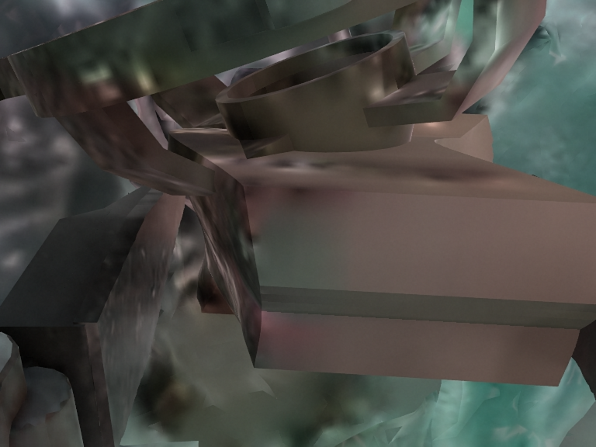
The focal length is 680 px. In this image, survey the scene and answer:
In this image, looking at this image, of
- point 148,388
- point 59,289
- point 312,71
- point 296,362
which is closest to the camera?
point 59,289

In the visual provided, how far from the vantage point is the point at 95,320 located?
76 mm

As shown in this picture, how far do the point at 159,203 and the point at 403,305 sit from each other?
1.66 inches

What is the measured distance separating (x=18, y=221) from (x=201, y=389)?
0.243 ft

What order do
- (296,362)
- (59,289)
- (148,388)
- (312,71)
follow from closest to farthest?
(59,289)
(296,362)
(312,71)
(148,388)

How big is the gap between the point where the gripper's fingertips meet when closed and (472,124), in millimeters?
31

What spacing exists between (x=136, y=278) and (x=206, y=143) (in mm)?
26

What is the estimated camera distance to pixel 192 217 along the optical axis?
224 mm

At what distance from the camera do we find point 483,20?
0.083 m

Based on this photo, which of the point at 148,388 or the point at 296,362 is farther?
the point at 148,388

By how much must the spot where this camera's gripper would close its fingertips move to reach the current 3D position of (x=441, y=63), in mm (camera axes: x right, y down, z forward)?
(28, -34, 43)

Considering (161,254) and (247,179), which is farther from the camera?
(161,254)

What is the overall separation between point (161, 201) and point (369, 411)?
0.354 ft

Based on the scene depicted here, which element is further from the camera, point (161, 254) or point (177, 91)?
point (177, 91)

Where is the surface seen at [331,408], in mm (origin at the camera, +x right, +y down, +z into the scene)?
(10, 53, 195)

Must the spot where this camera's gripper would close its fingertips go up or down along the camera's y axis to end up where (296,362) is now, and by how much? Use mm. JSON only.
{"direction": "down", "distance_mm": 29}

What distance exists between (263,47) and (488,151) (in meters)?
0.090

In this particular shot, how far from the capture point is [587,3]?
141 millimetres

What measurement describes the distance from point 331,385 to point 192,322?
5.3 cm

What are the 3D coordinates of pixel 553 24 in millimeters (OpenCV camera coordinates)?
(54, -42, 144)

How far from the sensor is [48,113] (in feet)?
0.300

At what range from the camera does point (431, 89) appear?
0.327ft

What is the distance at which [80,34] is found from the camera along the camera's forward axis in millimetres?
78

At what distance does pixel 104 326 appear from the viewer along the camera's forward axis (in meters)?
0.078

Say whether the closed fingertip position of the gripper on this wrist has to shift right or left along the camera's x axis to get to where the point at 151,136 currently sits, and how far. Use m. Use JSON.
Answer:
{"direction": "left", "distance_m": 0.029}

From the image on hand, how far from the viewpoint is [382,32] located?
0.121 m

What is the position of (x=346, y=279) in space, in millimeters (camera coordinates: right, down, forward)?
(6, 7, 89)
